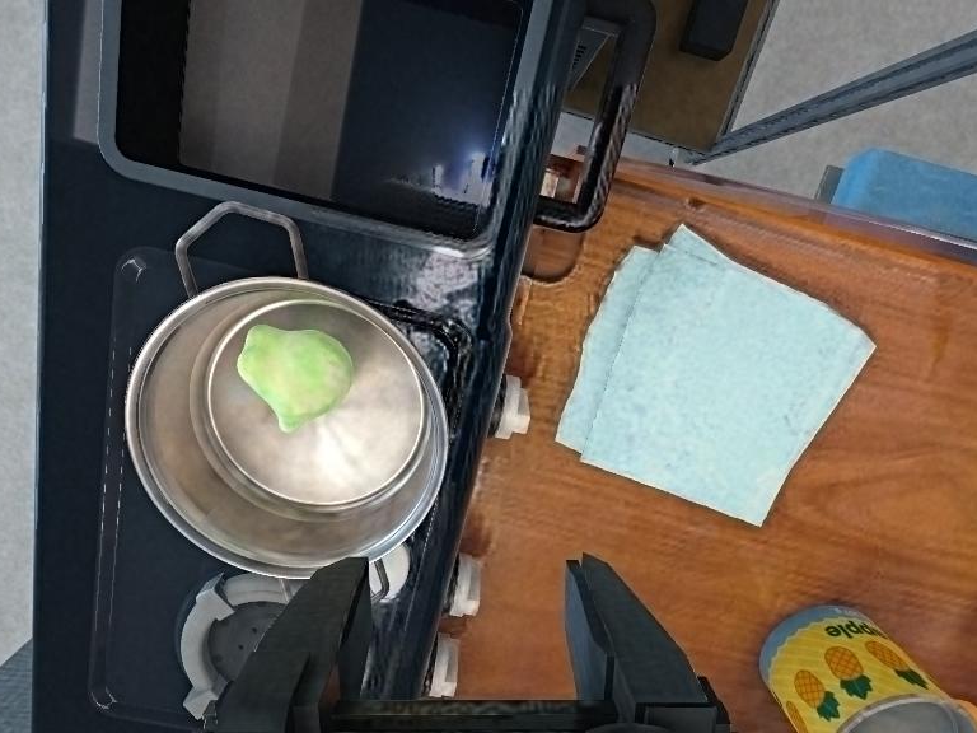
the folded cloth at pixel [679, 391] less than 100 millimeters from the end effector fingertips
No.

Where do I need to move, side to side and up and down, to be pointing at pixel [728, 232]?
113 millimeters right; 97 millimeters up.

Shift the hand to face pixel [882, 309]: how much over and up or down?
187 millimeters right; 63 millimeters up.

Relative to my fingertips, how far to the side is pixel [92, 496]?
153 millimeters left.

